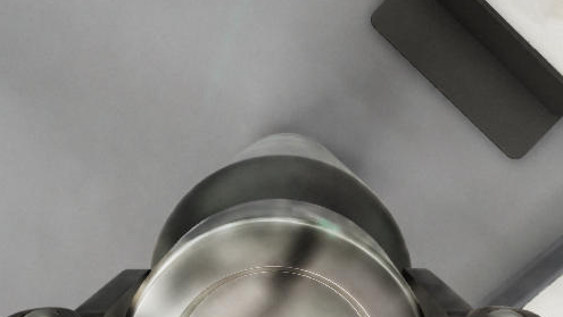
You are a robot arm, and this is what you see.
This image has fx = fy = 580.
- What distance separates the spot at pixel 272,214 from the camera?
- 10.3cm
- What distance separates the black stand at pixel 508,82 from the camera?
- 36.7cm
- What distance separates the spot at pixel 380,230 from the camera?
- 14.6cm
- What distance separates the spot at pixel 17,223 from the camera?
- 37.2cm
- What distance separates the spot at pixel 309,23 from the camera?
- 36.8cm
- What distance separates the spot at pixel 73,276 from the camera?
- 37.4cm
